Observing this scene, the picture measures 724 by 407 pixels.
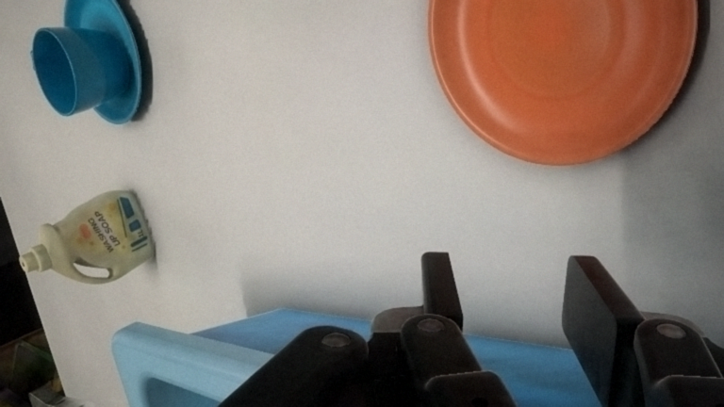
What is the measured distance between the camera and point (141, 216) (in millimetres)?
496

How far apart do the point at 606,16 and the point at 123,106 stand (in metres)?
0.35

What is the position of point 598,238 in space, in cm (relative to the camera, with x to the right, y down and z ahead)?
(9.2, 1.4, 24.9)

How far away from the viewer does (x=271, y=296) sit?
1.362 ft

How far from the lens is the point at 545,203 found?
10.23 inches

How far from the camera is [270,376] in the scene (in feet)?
0.35

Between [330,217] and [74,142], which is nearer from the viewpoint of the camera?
[330,217]

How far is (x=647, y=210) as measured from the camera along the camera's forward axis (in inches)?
9.16

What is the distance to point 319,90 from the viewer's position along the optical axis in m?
0.33

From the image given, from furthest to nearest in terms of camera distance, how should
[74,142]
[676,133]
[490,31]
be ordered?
[74,142] > [490,31] > [676,133]

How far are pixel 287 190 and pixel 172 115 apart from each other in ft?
0.37

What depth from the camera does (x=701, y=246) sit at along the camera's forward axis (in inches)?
8.81

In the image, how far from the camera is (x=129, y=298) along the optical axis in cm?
56.9

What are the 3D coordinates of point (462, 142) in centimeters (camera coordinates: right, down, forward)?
(4.4, -2.6, 27.8)

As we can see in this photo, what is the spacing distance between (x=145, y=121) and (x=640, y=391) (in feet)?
1.32

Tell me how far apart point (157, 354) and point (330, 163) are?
0.13 metres

